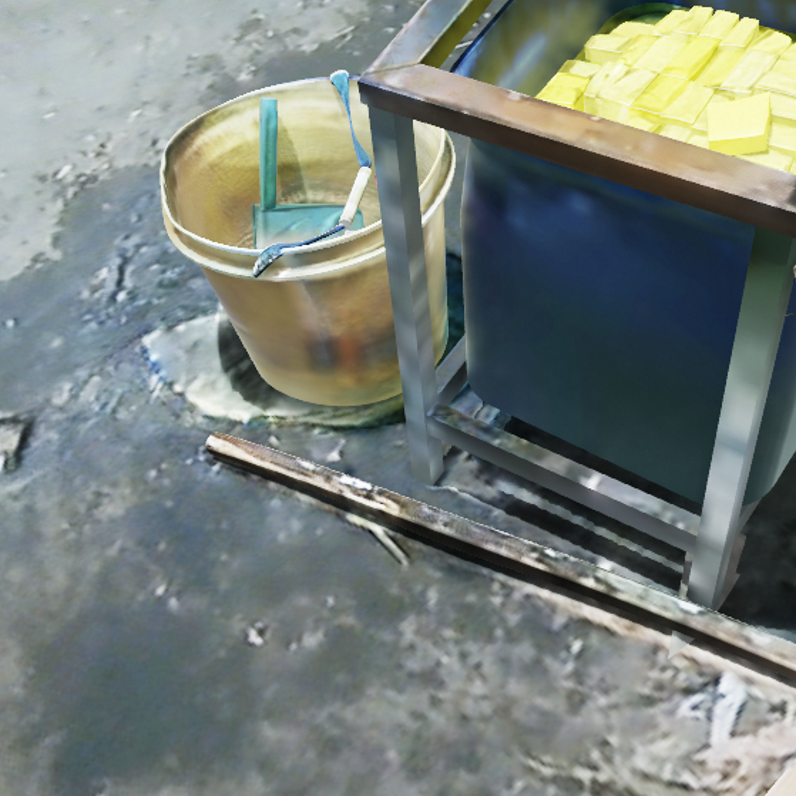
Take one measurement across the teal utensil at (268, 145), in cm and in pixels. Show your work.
Real size ~ 7.9 cm
Edges: (268, 97), (268, 177)
Apparent size = 177 - 97 = 80 px
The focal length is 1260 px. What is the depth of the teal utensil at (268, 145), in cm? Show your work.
Distance from the camera = focal length * real size / apparent size = 1260 * 7.9 / 80 = 124.4 cm
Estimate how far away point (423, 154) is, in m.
1.224
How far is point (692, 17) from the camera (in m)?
1.015
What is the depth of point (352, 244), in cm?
111.0
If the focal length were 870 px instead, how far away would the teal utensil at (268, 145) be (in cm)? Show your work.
Distance from the camera = focal length * real size / apparent size = 870 * 7.9 / 80 = 85.9 cm
